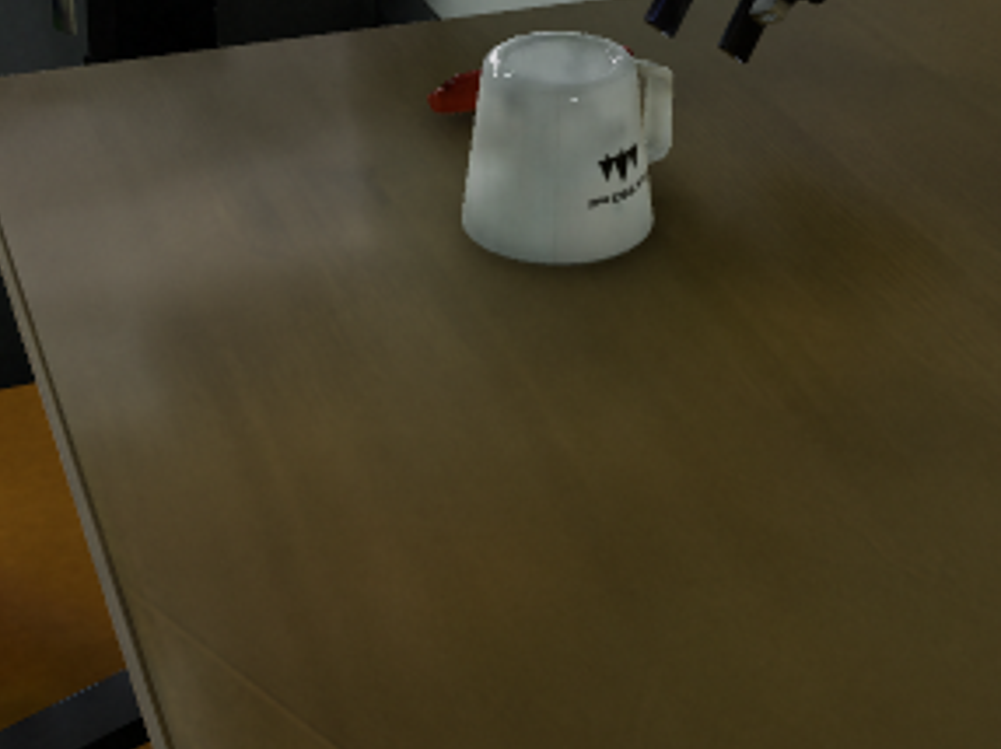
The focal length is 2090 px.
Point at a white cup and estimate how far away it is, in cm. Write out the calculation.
Position in the image: (575, 99)
Edges: (553, 265), (586, 35)
Apparent span = √((586 − 553)² + (265 − 35)²) = 232 px
Actual span ≈ 11.7 cm
Distance from the camera = focal length × actual span ÷ apparent span = 2090 × 11.7 ÷ 232 = 105.4 cm
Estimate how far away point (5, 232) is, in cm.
101.3
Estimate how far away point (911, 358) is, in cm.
94.4
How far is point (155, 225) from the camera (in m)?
1.03
